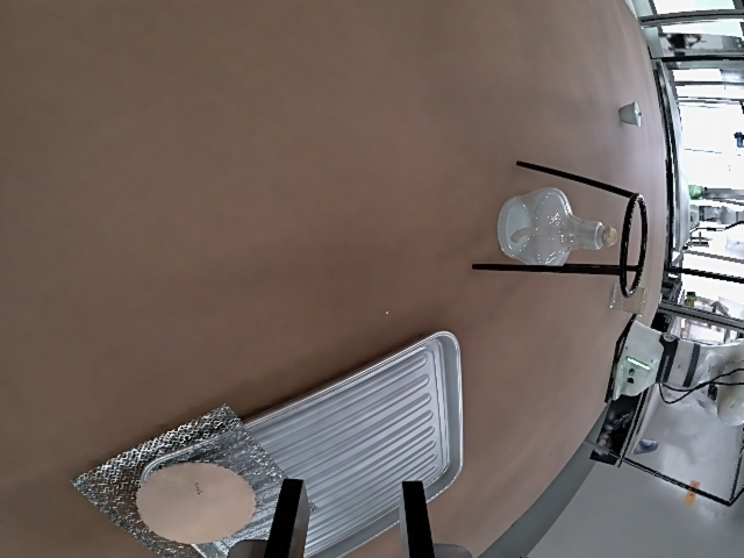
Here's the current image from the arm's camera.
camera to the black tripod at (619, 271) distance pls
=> Roughly 185 millimetres from the viewpoint.
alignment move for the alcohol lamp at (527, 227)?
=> Needs 132 millimetres right and 76 millimetres up to point at the alcohol lamp at (527, 227).
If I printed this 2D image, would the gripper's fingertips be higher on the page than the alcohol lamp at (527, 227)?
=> No.
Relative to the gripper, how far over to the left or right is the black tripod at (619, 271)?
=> About 177 millimetres right, I think.
